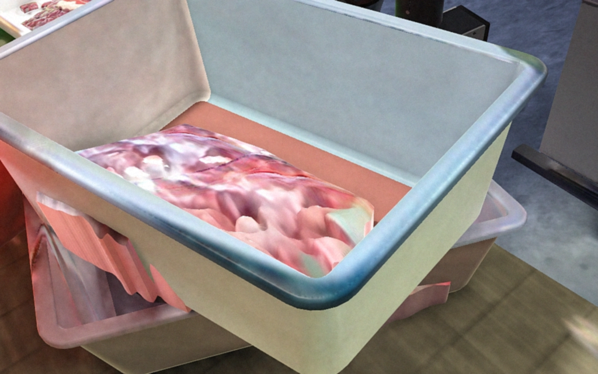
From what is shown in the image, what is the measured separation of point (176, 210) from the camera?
19.8 cm

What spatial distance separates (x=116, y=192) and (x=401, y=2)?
0.355m

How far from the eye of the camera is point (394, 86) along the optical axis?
309 mm

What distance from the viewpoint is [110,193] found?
8.15 inches

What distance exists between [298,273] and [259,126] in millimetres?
227

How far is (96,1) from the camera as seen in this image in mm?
333

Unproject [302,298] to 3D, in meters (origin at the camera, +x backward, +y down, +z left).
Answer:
(-0.166, 0.034, -0.001)

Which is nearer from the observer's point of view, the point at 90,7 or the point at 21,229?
the point at 90,7

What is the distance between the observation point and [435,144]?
31.3cm

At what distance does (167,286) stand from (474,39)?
0.199 metres

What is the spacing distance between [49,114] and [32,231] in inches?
2.89

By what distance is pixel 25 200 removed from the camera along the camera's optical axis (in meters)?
0.355

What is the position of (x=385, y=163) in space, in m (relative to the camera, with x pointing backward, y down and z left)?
(-0.344, -0.015, -0.055)

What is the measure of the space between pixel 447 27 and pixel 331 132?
0.239 meters

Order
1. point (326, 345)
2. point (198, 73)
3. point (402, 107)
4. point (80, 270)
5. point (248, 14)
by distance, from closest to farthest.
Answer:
point (326, 345) < point (402, 107) < point (248, 14) < point (80, 270) < point (198, 73)

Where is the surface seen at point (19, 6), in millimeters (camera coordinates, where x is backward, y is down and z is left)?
(-742, -247, 383)

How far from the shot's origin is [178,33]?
0.385 meters

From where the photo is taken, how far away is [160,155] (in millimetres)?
335

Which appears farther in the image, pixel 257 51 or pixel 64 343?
pixel 257 51

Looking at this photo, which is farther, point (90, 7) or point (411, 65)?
point (90, 7)

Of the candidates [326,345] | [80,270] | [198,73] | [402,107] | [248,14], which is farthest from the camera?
[198,73]

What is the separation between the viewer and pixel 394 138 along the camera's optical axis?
329 mm

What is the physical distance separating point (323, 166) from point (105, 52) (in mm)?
156
